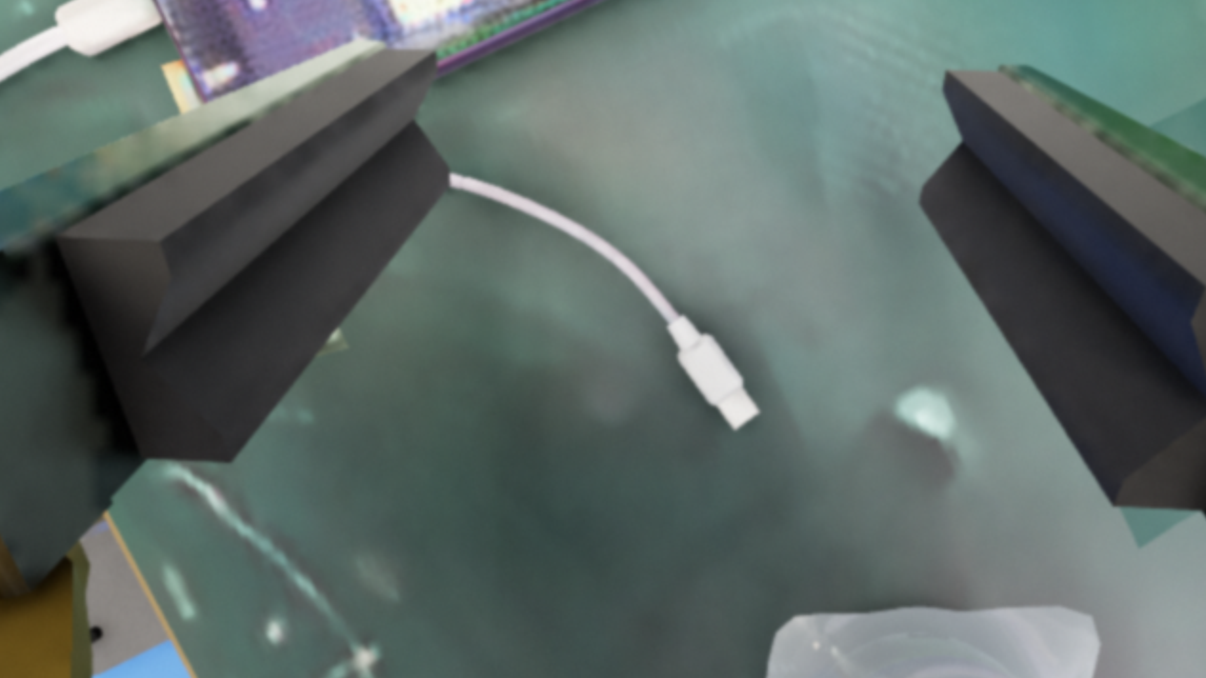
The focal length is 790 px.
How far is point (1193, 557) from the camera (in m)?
0.189
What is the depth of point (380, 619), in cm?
18.2
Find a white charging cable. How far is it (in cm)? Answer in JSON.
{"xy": [580, 229], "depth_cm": 17.7}
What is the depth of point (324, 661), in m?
0.182
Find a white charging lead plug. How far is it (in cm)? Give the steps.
Pixel: (707, 374)
Endpoints: (674, 320), (747, 420)
Size in pixels = √((747 - 674)² + (420 - 320)²) = 124 px
Physical size ≈ 2.8 cm
Depth = focal length · physical size / size in pixels = 790 · 2.8 / 124 = 17.8 cm
